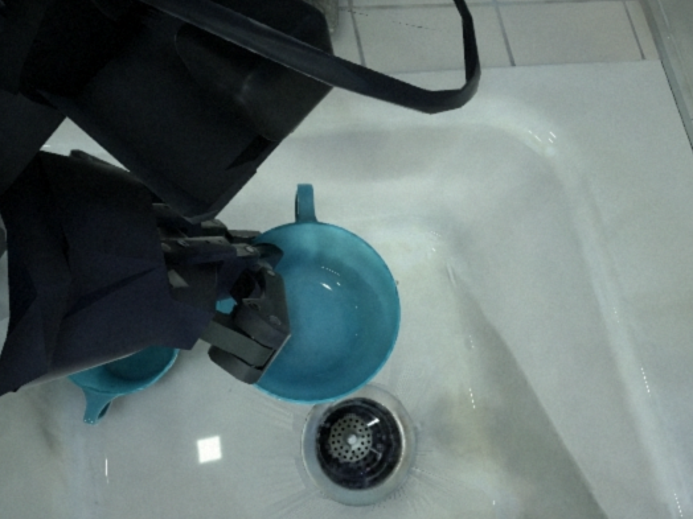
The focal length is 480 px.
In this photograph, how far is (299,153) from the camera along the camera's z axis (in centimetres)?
35.0

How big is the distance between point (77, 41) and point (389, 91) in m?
0.07

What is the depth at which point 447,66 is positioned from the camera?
34.8cm

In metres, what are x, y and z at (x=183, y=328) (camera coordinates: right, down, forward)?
(-0.058, 0.025, 0.170)

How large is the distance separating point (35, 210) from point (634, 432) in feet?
1.15

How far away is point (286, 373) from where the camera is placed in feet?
0.95

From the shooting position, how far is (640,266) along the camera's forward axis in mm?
328

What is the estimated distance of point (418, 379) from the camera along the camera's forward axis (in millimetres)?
486

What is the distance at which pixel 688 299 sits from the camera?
1.072ft

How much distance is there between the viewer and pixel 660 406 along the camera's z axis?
0.30 meters

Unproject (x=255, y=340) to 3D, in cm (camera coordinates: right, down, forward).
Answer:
(-3.4, 3.1, 18.1)

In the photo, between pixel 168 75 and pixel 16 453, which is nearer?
pixel 168 75

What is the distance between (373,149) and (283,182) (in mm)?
77

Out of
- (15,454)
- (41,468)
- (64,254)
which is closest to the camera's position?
(64,254)

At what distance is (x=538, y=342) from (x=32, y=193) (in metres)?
0.38

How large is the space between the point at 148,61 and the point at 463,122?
283 mm

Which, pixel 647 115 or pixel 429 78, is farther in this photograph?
pixel 647 115

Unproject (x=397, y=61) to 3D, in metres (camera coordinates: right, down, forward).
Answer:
(0.036, -0.138, 0.342)

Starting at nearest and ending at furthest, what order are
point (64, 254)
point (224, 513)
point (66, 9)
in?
point (66, 9)
point (64, 254)
point (224, 513)

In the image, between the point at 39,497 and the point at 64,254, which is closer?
the point at 64,254

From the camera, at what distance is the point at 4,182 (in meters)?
0.11

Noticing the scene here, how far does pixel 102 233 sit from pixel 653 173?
1.207ft

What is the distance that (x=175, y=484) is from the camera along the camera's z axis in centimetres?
42.3
